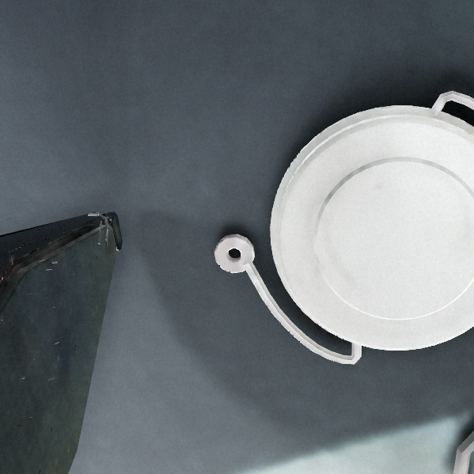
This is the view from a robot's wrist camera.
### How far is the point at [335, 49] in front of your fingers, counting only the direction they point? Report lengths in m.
Looks like 0.011 m.

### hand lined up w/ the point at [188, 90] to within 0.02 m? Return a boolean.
False

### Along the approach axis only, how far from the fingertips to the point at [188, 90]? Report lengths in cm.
Something like 1.0 cm.

